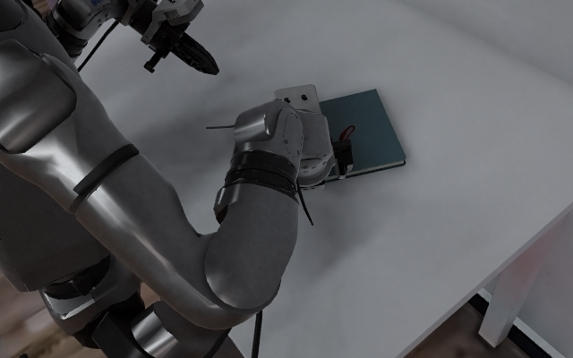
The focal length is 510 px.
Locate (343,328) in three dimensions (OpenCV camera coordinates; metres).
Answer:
(0.062, 0.164, 0.560)

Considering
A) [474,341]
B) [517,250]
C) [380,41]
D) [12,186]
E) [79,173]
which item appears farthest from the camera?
[474,341]

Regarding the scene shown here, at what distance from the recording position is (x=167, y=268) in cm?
35.4

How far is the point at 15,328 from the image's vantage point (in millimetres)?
1476

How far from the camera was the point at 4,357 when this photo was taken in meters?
1.421

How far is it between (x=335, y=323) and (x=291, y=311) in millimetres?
52

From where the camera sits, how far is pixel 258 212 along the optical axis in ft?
1.273

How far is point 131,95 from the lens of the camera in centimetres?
87.1

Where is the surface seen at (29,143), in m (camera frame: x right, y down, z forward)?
(-0.175, -0.024, 0.348)

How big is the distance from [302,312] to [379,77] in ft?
1.356

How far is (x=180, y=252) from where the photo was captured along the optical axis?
35.8 centimetres

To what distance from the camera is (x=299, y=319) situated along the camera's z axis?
573 mm

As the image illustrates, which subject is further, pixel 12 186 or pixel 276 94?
pixel 276 94

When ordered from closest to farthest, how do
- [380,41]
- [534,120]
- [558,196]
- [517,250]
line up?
[517,250], [558,196], [534,120], [380,41]

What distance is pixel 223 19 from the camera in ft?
3.221

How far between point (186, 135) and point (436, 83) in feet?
1.289

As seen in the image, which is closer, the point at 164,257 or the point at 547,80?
the point at 164,257

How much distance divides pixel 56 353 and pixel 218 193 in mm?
1240

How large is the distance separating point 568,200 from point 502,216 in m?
0.082

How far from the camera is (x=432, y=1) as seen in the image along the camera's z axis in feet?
2.899

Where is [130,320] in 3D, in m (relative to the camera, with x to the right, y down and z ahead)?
(-0.206, 0.187, 0.673)

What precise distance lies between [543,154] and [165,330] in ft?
1.774
